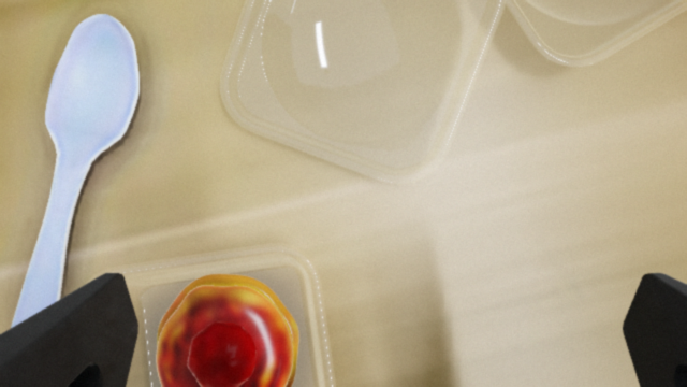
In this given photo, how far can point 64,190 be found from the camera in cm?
17.1

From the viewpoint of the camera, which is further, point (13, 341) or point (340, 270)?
point (340, 270)

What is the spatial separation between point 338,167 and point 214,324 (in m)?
0.065

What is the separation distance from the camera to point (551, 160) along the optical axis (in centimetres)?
18.0

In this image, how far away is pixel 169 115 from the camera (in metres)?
0.181

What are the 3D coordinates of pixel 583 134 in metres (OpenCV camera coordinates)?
(0.083, -0.020, 0.181)

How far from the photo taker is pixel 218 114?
0.596 feet

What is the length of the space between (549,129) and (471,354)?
81mm

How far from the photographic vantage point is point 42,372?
66mm

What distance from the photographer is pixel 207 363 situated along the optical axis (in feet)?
0.486

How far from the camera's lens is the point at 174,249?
6.95 inches

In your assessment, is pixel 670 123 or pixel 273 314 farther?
pixel 670 123

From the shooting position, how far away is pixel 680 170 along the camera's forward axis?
0.179 metres

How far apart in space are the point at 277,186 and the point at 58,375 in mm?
114

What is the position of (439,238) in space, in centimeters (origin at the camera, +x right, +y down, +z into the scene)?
(3.3, 1.5, 17.7)

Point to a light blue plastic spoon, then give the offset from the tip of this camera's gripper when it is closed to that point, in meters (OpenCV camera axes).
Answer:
[108,102], offset (-0.087, -0.050, 0.085)

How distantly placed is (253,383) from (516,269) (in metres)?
0.093

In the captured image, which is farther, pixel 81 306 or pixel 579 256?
pixel 579 256
